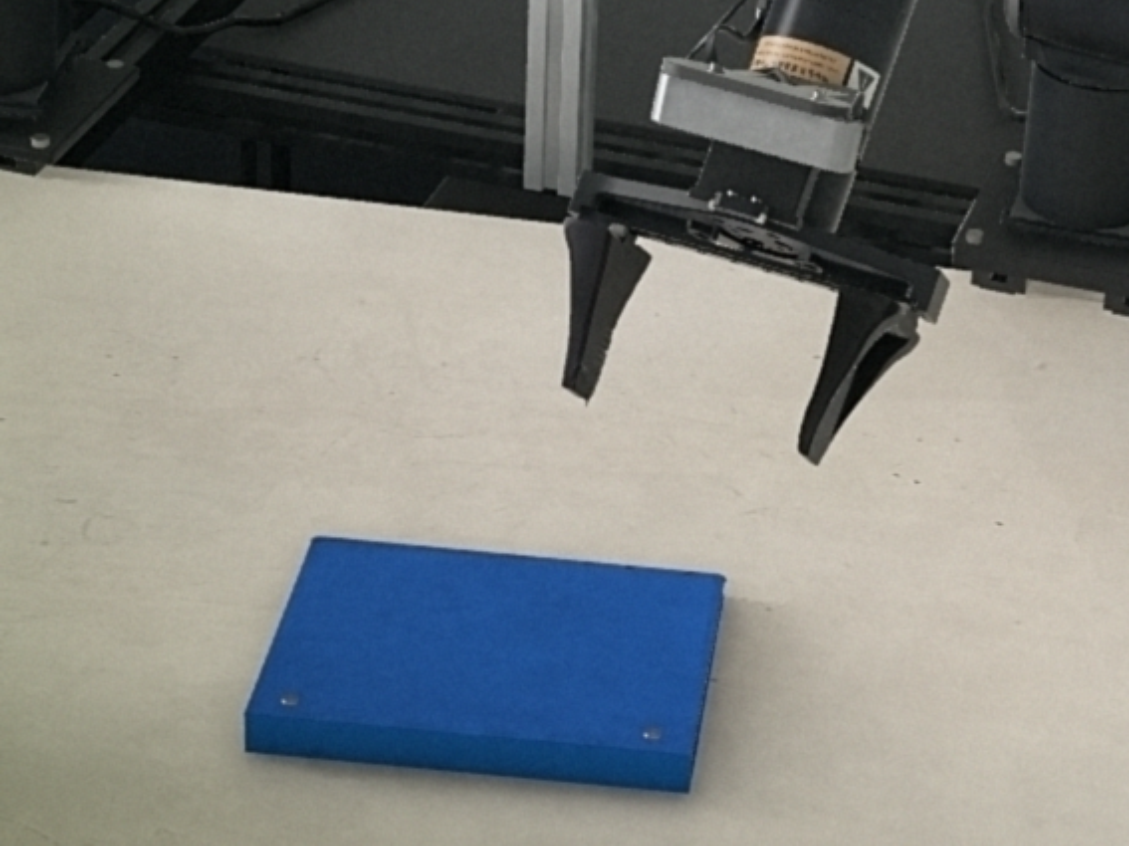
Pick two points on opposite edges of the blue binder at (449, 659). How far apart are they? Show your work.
True span ≈ 19.0 cm
Opposite edges: (271, 642), (708, 684)
Span in the image = √((708 - 271)² + (684 - 642)²) = 439 px
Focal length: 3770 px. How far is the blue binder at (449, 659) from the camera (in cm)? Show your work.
Distance from the camera = focal length · true span / span in the image = 3770 · 19.0 / 439 = 163.2 cm
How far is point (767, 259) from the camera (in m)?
1.567
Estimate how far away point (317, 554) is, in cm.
170.5
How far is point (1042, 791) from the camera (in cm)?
162.5
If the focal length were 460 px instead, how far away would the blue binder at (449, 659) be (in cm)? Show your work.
Distance from the camera = focal length · true span / span in the image = 460 · 19.0 / 439 = 19.9 cm
